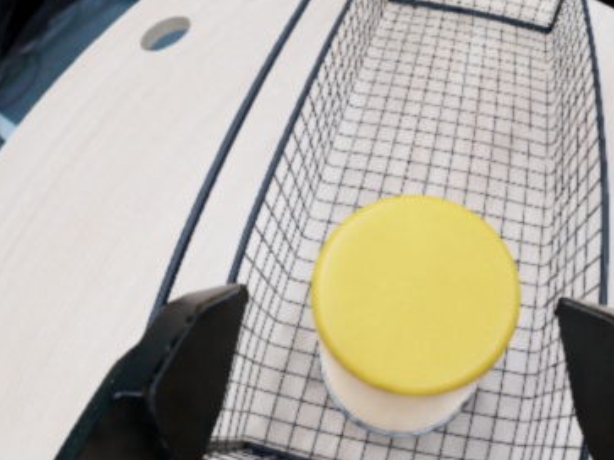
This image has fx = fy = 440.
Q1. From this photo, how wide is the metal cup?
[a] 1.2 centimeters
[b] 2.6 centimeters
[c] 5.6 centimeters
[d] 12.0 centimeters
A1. c

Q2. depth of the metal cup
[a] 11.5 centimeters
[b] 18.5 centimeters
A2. a

